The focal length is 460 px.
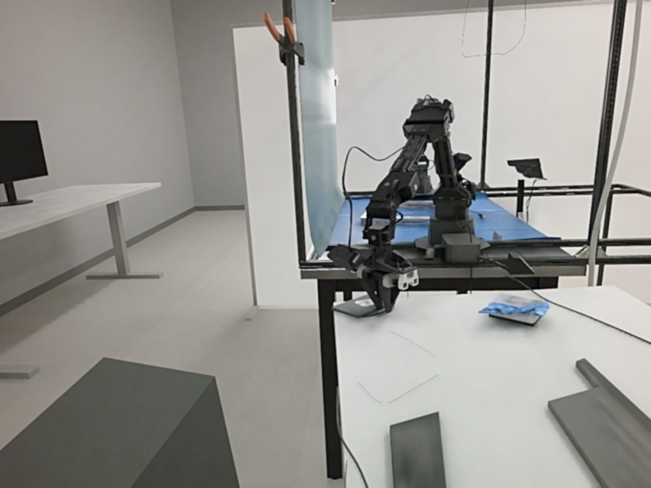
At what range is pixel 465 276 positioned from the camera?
120.1 cm

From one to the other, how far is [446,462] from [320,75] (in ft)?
4.511

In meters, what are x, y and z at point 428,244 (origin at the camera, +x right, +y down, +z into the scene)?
(0.297, 0.001, 1.319)

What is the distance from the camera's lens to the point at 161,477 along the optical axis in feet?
1.243

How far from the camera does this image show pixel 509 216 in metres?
1.748

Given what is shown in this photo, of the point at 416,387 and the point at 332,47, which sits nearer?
the point at 416,387

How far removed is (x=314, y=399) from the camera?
74.92 inches

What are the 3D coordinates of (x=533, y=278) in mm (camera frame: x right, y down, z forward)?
(568, 95, 1245)

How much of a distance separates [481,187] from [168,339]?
184.8 centimetres

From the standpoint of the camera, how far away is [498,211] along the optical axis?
6.059ft

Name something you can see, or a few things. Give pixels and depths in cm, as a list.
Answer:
- case (511,308): 88.1 cm
- dark grey bracket (425,461): 53.5 cm

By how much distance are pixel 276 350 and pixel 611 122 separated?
1763 mm

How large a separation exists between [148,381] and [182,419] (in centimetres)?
5.8

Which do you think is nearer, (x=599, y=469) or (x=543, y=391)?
(x=599, y=469)

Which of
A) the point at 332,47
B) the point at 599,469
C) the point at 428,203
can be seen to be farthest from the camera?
the point at 332,47

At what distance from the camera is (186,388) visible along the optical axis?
1.426 feet

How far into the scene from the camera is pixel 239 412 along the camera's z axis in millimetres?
1841

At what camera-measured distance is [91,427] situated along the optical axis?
38.8cm
